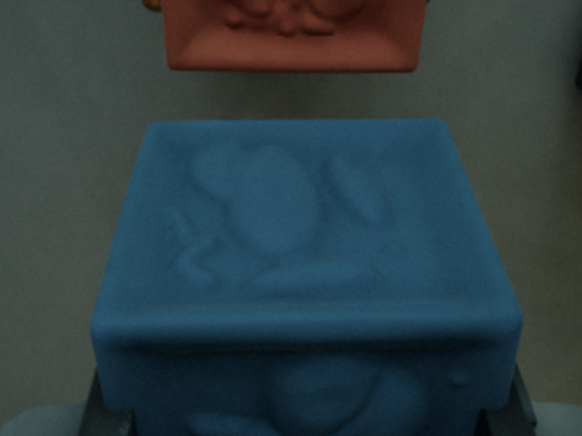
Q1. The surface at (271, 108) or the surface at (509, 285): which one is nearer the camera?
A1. the surface at (509, 285)

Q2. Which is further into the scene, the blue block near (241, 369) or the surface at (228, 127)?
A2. the surface at (228, 127)

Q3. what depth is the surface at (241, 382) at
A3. approximately 0.099 m

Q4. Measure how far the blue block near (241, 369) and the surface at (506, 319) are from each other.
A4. approximately 0.035 m

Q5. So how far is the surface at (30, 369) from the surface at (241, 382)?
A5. approximately 0.329 m

